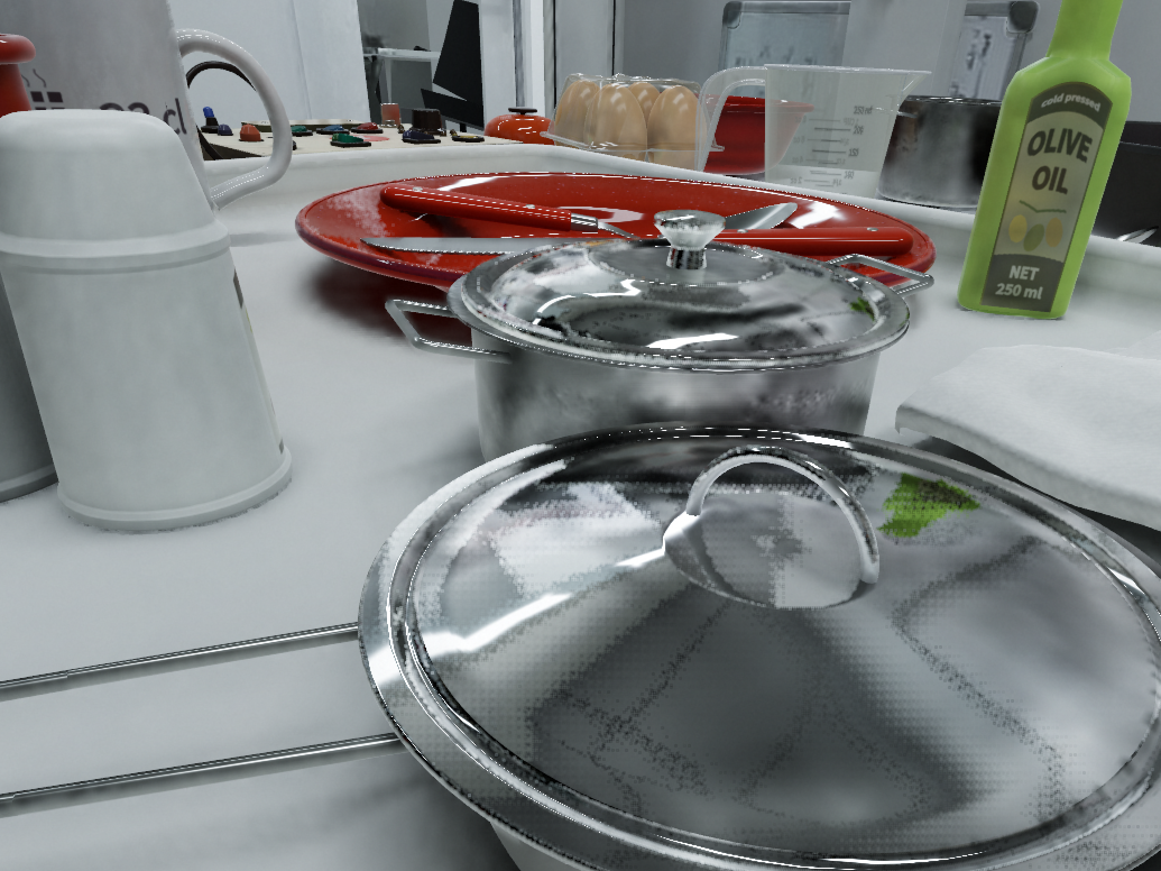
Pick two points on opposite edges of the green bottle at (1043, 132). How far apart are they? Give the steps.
True size ≈ 4.3 cm
Edge pixels: (998, 119), (1114, 154)
Size in pixels = sqrt((1114 - 998)^2 + (154 - 119)^2) = 121 px
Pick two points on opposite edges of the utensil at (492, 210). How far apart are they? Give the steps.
True size ≈ 11.2 cm
Edge pixels: (379, 193), (625, 231)
Size in pixels = sqrt((625 - 379)^2 + (231 - 193)^2) = 249 px
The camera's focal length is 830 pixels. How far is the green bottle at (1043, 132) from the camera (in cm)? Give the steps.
Depth = focal length * true size / size in pixels = 830 * 4.3 / 121 = 29.5 cm
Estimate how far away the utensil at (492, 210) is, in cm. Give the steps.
Depth = focal length * true size / size in pixels = 830 * 11.2 / 249 = 37.3 cm
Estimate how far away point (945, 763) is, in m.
0.074
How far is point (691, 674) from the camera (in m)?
0.081
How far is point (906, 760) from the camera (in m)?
0.074
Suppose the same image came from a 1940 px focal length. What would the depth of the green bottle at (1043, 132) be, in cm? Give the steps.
Depth = focal length * true size / size in pixels = 1940 * 4.3 / 121 = 68.9 cm
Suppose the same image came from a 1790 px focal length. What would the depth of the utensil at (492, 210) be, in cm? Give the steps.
Depth = focal length * true size / size in pixels = 1790 * 11.2 / 249 = 80.5 cm
